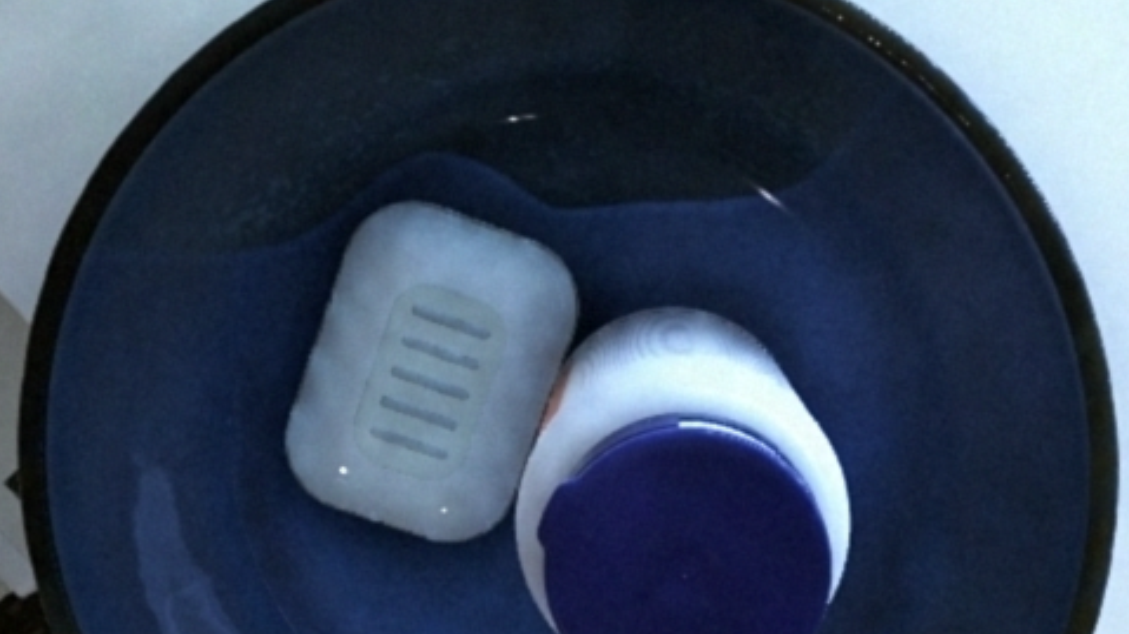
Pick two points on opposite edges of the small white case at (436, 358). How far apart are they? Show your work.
Actual span ≈ 6.0 cm
Edge pixels: (381, 522), (484, 221)
Span in pixels = √((484 − 381)² + (522 − 221)²) = 318 px
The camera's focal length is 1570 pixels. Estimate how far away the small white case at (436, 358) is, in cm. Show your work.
Depth = focal length × actual span ÷ span in pixels = 1570 × 6.0 ÷ 318 = 29.6 cm
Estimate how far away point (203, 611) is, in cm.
29.7
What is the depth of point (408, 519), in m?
0.300
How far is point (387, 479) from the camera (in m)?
0.295
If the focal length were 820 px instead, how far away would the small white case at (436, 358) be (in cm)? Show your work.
Depth = focal length × actual span ÷ span in pixels = 820 × 6.0 ÷ 318 = 15.5 cm
